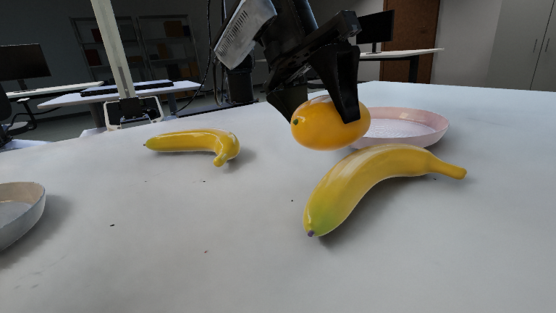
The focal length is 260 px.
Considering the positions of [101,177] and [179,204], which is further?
[101,177]

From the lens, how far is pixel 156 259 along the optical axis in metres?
0.198

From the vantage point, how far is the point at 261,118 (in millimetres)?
587

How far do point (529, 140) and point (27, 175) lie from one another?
71.5 centimetres

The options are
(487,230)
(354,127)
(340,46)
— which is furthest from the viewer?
(354,127)

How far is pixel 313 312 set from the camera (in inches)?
5.77

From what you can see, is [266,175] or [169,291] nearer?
[169,291]

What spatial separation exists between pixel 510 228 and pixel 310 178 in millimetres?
174

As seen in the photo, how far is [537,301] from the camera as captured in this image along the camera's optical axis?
0.459ft

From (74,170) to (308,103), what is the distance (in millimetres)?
375

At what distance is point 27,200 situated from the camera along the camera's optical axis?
306 millimetres

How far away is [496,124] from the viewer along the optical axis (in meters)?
0.405

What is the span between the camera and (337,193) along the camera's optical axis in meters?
0.203

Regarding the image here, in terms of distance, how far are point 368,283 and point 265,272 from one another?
0.067 m

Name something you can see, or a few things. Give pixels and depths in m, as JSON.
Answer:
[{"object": "yellow banana", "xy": [410, 160], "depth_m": 0.261}, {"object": "flat electronics", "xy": [110, 90], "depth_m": 0.958}]

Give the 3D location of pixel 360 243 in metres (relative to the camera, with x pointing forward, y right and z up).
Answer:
(0.194, 0.062, -0.065)

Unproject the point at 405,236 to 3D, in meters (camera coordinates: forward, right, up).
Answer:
(0.195, 0.097, -0.061)

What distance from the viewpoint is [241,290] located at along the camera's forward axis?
16.5 centimetres
